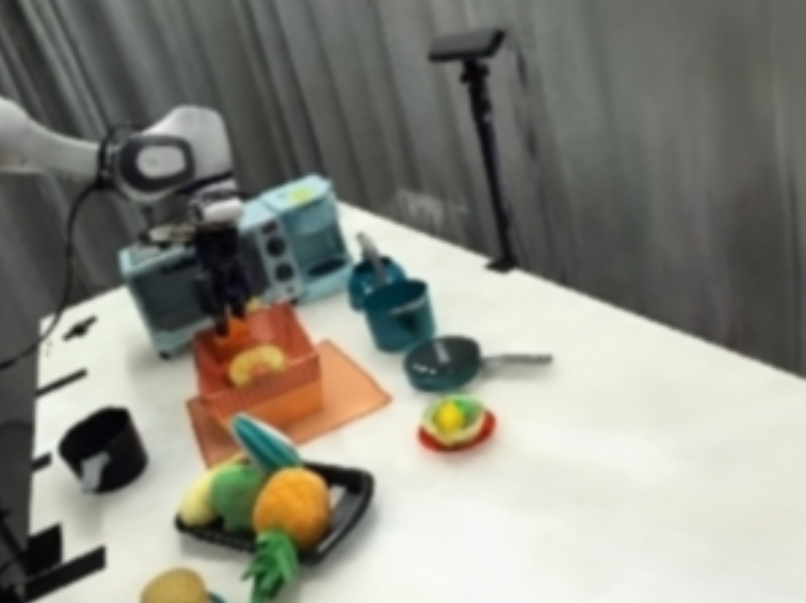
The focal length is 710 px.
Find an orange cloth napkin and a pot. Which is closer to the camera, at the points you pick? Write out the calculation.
Orange cloth napkin: at (350, 385), depth ≈ 110.9 cm
Pot: at (104, 455), depth ≈ 100.3 cm
Depths: 100.3 < 110.9
Closer to the camera: pot
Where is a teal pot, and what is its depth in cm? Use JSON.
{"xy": [407, 328], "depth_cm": 112.8}
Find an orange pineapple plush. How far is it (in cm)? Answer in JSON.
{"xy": [293, 520], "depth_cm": 76.1}
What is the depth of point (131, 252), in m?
1.437
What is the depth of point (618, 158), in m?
1.069
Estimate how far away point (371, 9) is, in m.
2.023
